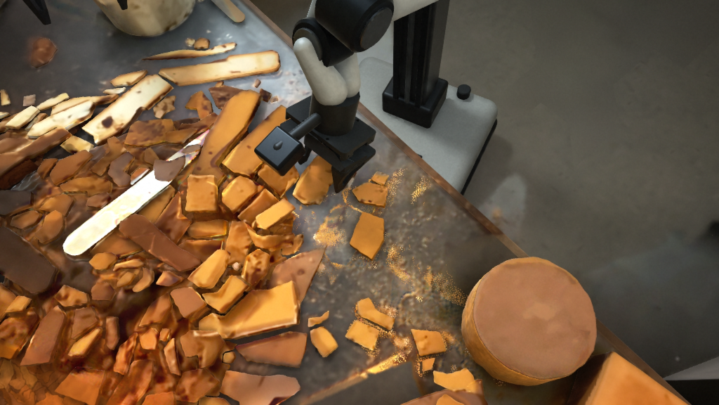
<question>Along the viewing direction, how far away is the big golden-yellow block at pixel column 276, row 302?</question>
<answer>59.2 cm</answer>
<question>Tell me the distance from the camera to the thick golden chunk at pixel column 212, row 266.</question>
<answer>58.1 cm</answer>
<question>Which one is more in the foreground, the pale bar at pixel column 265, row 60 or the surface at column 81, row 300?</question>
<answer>the surface at column 81, row 300</answer>
